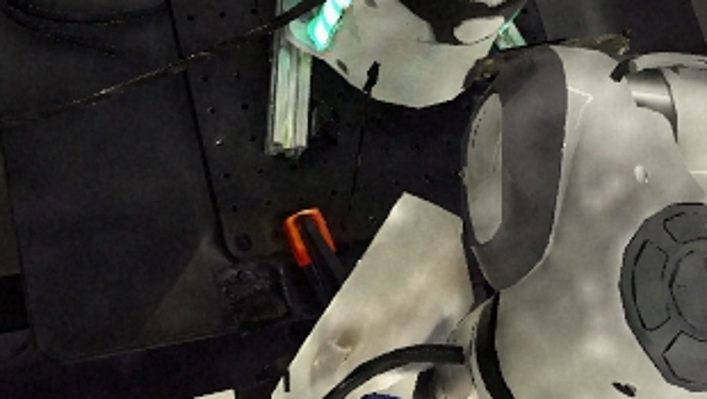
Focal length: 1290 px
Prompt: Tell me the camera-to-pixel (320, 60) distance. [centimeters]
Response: I'd say 98.6 cm.

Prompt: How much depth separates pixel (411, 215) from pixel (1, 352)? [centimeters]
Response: About 92.1 cm further away.

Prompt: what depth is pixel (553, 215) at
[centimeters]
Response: Its depth is about 53.5 cm.

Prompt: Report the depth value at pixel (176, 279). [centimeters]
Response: The camera is 91.0 cm from pixel (176, 279).

